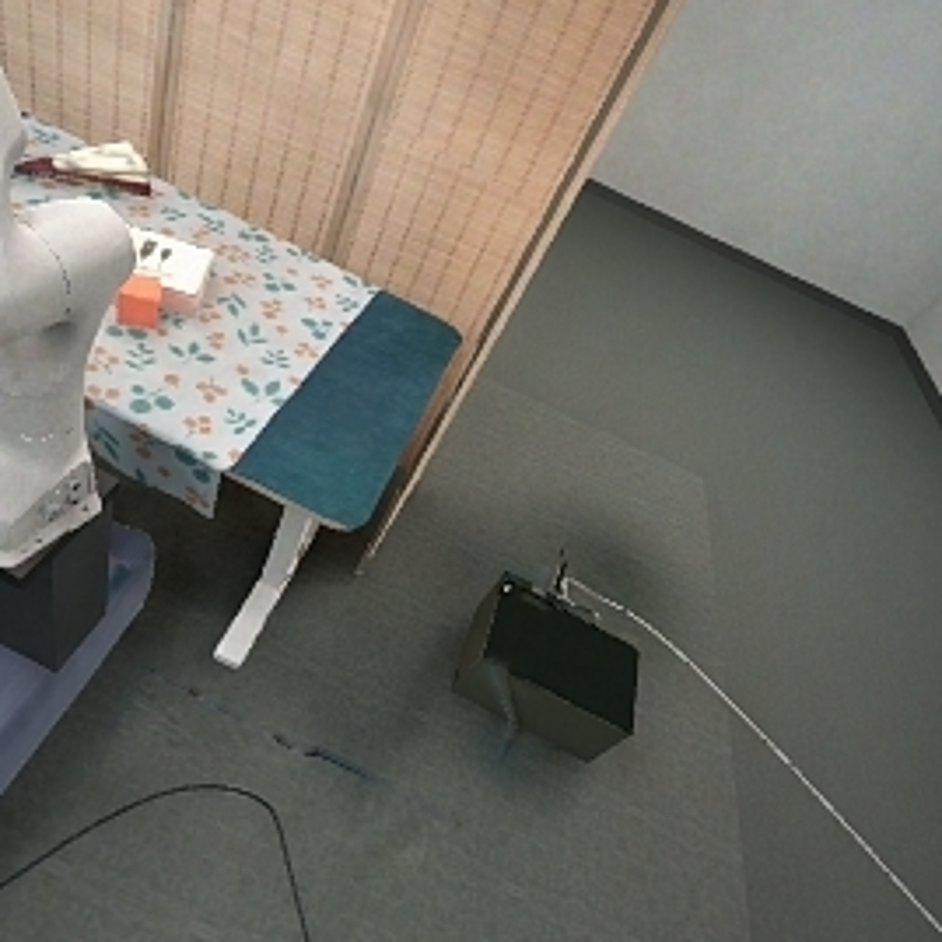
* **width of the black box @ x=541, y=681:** 0.5 metres.
